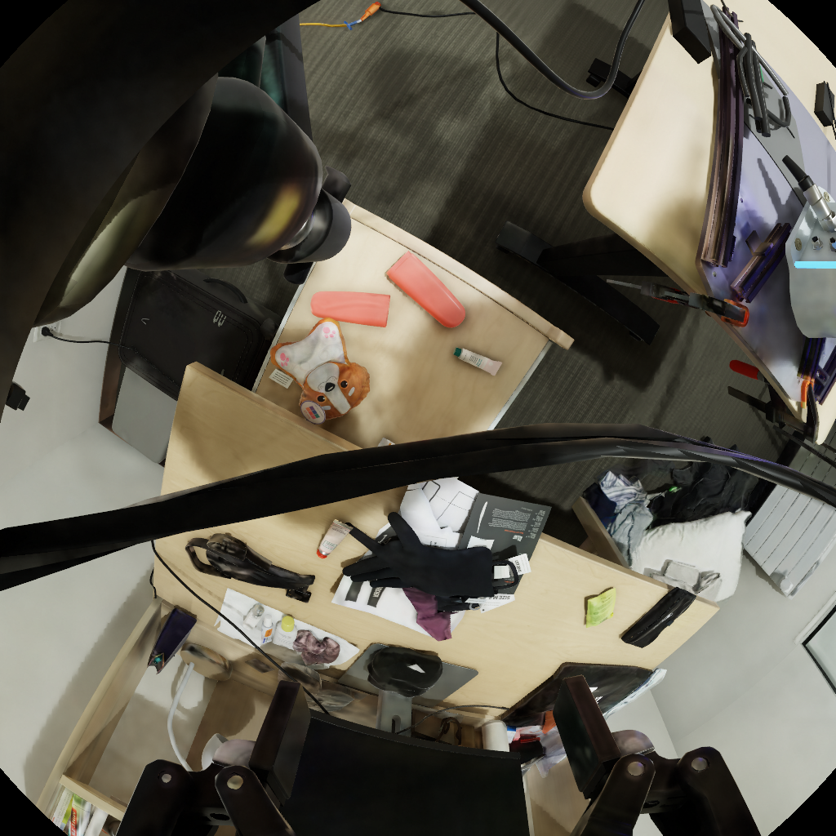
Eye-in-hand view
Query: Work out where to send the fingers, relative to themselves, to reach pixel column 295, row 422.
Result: Left by 165 mm; up by 35 mm; forward by 373 mm
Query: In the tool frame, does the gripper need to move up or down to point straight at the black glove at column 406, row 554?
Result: Down
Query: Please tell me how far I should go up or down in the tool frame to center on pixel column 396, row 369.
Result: Up by 102 mm
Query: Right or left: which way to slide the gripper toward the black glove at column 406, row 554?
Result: Left
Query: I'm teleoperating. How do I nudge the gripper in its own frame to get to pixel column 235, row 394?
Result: Left by 248 mm; up by 74 mm; forward by 362 mm
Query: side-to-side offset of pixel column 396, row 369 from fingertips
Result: Left by 35 mm
